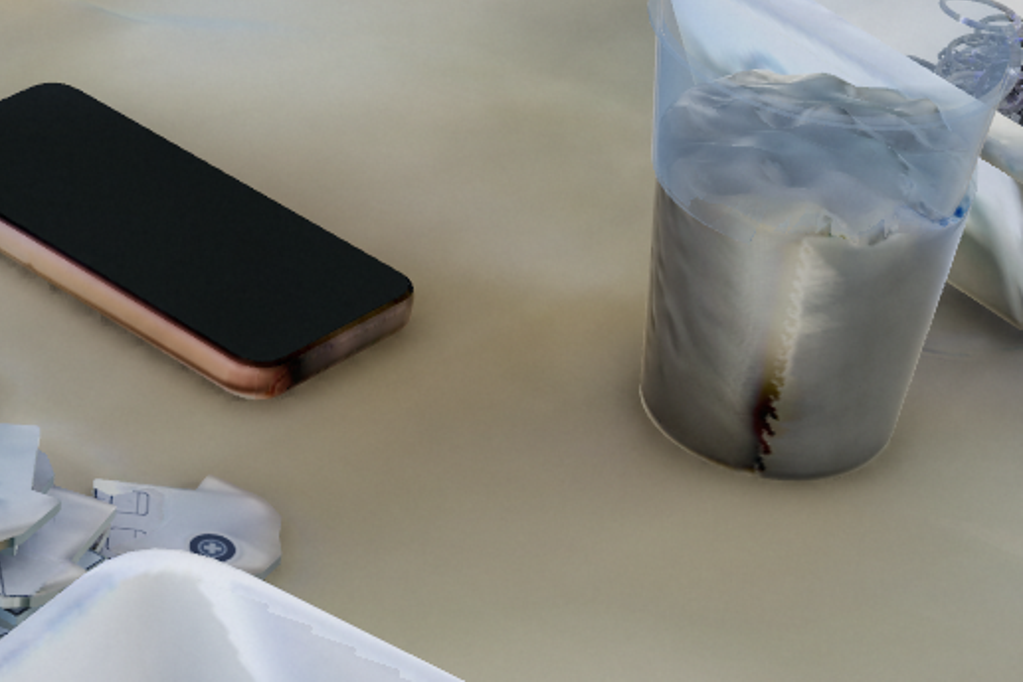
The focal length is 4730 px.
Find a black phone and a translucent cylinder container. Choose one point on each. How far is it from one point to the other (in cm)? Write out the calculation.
Black phone: pixel (119, 184), depth ≈ 137.6 cm
Translucent cylinder container: pixel (832, 40), depth ≈ 131.5 cm
Difference across the image ≈ 20.1 cm
Depth difference = 137.6 - 131.5 = 6.1 cm
Straight-line distance = √(difference across the image² + depth difference²) = √(20.1² + 6.1²) = 21.0 cm
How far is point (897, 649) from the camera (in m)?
1.24
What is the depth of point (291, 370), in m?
1.31
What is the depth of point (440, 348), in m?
1.34
